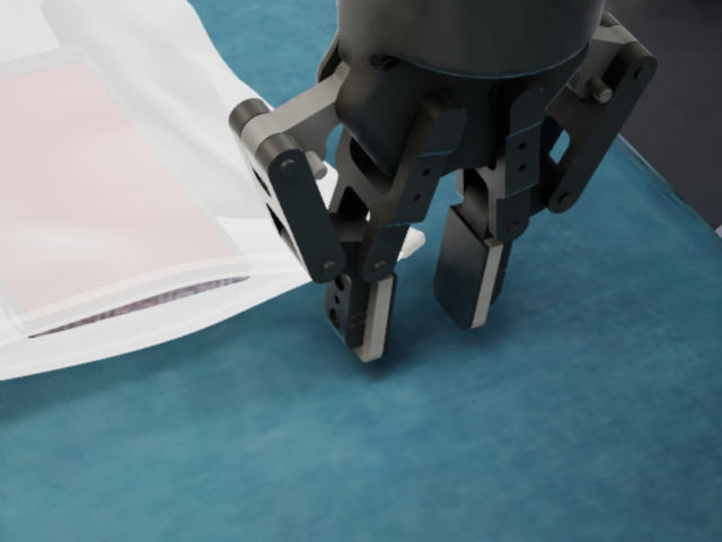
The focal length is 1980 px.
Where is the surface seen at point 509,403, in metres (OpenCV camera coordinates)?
(0.048, 0.042, 0.636)

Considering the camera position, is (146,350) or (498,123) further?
(146,350)

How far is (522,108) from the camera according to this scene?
565 mm

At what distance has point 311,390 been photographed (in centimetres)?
62.8

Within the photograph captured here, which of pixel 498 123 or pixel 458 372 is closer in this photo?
pixel 498 123

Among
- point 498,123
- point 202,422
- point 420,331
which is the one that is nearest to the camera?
point 498,123

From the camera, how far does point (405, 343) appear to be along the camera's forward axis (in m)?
0.65

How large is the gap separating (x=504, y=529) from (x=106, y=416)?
0.13 meters

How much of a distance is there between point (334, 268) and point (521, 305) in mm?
111

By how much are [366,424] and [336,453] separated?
1.6 centimetres

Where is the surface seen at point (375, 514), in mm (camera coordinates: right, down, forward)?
(4, 73, 594)

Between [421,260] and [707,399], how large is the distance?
4.25 inches

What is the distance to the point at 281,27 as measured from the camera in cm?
76.7

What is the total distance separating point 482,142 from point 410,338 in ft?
0.31

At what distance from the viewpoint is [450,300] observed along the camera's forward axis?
64.2 centimetres

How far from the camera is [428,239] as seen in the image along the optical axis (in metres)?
0.69

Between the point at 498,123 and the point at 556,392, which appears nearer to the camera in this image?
the point at 498,123

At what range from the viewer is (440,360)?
64.6cm

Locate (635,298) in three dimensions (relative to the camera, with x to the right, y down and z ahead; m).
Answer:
(0.094, 0.009, 0.681)

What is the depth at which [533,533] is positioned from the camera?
597 mm

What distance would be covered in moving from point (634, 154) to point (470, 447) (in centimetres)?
17.0

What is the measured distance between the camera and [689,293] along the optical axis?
27.04 inches

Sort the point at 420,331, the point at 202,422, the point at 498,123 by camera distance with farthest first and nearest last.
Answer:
the point at 420,331 → the point at 202,422 → the point at 498,123
